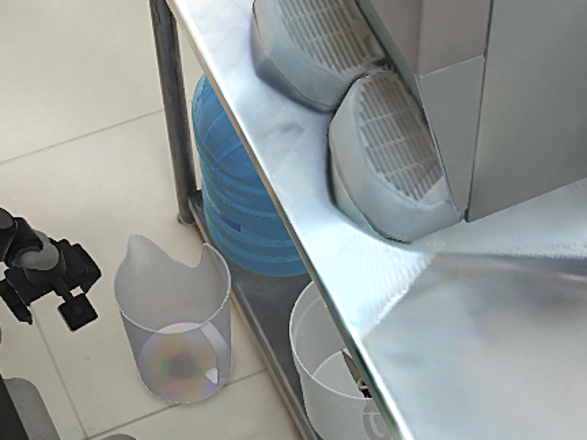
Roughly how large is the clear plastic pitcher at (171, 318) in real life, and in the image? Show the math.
Real size ≈ 25.2 cm
Edges: (171, 258), (173, 403)
Size in pixels = √((173 − 171)² + (403 − 258)²) = 145 px
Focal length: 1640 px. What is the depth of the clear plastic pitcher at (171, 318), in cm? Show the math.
Distance = focal length × real size / size in pixels = 1640 × 25.2 / 145 = 285.0 cm
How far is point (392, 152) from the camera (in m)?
2.07
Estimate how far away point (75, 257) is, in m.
2.37
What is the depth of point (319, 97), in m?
2.16
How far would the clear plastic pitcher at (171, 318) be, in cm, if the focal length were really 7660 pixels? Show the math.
Distance = focal length × real size / size in pixels = 7660 × 25.2 / 145 = 1331.3 cm
